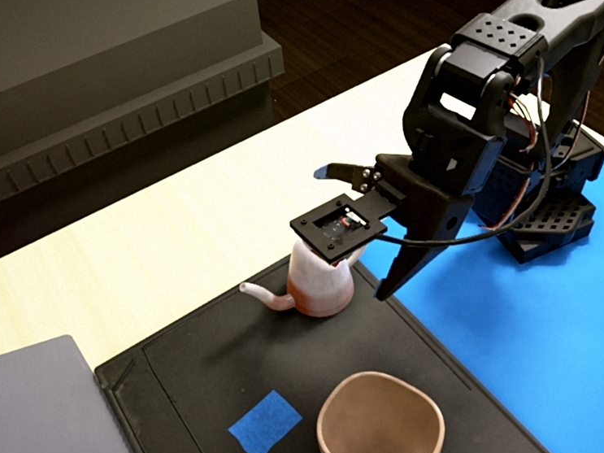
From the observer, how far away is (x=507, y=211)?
0.498m

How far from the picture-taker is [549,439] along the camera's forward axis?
17.99 inches

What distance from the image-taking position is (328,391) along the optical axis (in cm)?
49.4

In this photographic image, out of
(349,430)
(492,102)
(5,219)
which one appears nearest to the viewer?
(492,102)

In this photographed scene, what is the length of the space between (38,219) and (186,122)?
215 millimetres

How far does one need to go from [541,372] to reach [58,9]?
2.138 feet

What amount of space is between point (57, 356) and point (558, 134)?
46.1cm

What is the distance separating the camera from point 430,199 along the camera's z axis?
37.9 centimetres

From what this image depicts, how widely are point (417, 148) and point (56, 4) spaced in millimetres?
543

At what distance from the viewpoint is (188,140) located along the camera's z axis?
78.3 cm

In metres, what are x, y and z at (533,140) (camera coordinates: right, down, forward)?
(0.145, -0.054, 0.376)

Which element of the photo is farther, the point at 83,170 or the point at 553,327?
the point at 83,170

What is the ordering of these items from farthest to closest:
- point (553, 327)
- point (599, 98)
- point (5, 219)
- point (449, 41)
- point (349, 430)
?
point (449, 41), point (599, 98), point (5, 219), point (553, 327), point (349, 430)

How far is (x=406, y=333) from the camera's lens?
523 millimetres

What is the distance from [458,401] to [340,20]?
199.7 cm

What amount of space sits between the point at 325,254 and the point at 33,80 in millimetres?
427

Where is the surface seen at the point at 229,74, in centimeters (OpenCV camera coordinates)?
(-8.8, -18.5, 73.1)

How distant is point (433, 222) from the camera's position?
1.243 feet

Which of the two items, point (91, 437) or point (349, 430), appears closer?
point (349, 430)

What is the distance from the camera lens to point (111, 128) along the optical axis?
26.97 inches

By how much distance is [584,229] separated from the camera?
22.38 inches

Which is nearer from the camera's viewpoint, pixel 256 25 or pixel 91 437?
pixel 91 437

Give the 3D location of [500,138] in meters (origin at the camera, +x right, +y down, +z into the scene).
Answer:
(0.122, -0.054, 0.370)
